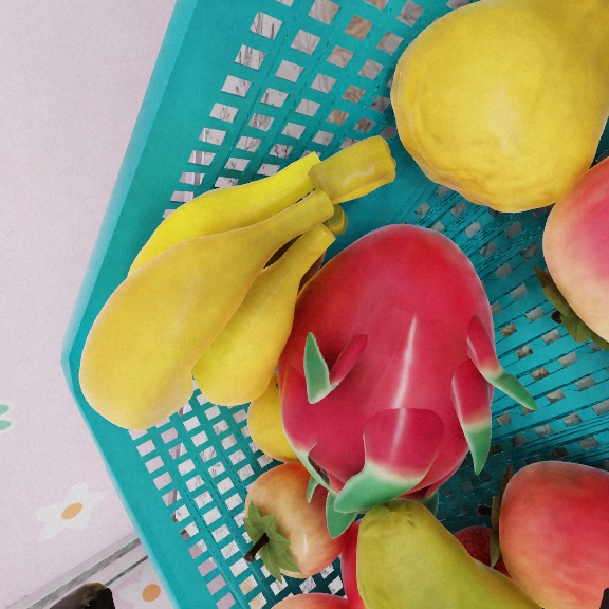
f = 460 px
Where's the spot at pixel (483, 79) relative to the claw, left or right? Pretty sure it's right.
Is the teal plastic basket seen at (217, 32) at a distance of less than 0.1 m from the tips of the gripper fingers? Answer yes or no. No.
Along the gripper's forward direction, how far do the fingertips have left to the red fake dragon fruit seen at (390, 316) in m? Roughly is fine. 0.08 m from the fingertips.
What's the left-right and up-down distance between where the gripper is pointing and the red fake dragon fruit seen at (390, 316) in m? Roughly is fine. Translate 0.01 m right and 0.03 m up.
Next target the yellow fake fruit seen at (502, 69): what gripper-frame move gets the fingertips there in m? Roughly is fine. Should be 0.04 m right, 0.10 m up and 0.07 m forward.
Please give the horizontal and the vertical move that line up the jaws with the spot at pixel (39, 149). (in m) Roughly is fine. Just 0.19 m left and 0.07 m up.
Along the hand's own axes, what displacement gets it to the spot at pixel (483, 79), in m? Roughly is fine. Using the gripper's own axes, the move from the fingertips to the spot at pixel (483, 79) is 0.03 m right, 0.10 m up and 0.07 m forward.
